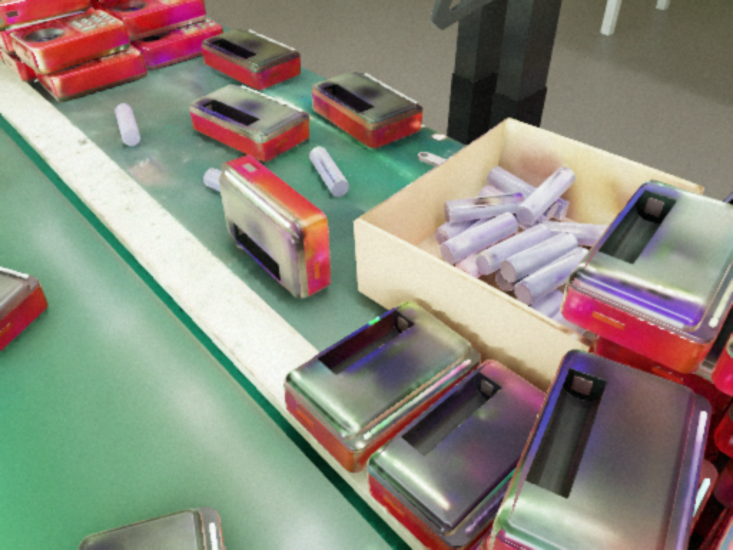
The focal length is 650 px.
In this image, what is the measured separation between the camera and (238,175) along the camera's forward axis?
0.499 m

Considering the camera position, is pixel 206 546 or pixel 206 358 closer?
pixel 206 546

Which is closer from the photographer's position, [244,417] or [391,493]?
[391,493]

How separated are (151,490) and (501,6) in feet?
3.097

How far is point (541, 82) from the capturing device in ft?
3.525

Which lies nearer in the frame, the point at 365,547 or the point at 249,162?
the point at 365,547

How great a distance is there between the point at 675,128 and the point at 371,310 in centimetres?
205.6

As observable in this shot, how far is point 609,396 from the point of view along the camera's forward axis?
0.996 ft

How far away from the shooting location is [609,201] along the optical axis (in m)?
0.538

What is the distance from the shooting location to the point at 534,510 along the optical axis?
10.31 inches

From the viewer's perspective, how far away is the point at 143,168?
2.103ft

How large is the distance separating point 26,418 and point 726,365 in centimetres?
41.0

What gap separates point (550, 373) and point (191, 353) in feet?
0.815

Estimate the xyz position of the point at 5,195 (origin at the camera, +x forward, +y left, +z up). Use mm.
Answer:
(614, 343, 75)

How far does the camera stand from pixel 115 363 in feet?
1.502

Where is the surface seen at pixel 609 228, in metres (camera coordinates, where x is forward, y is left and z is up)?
(0.346, -0.130, 0.025)

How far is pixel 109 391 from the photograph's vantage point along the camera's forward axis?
1.440 ft
